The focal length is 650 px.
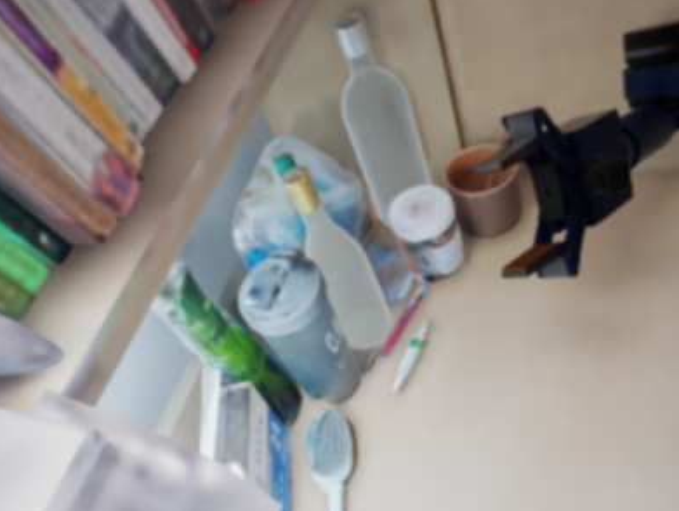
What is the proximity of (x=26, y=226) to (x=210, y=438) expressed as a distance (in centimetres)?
35.5

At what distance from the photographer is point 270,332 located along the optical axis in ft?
2.206

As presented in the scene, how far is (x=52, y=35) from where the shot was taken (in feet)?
1.156

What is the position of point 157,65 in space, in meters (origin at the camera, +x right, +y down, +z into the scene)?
(-0.121, -0.125, 0.428)

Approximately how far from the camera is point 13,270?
0.334 m

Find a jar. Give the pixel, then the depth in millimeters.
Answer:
(435, 259), 843 millimeters

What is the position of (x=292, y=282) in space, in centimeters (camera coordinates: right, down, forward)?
(-5.0, 2.9, 66.9)

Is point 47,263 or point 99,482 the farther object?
point 47,263

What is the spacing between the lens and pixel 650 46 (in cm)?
66.8

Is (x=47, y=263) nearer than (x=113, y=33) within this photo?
Yes

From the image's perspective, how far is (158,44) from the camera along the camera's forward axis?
0.427m

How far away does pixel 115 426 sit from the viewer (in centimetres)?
28.0

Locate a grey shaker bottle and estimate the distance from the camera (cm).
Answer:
[313, 369], 73.7 cm

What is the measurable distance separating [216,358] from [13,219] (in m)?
0.399

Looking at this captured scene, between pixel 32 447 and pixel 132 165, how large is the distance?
0.179 m

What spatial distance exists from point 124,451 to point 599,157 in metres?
0.456

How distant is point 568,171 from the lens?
0.539 m

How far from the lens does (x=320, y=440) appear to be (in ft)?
2.375
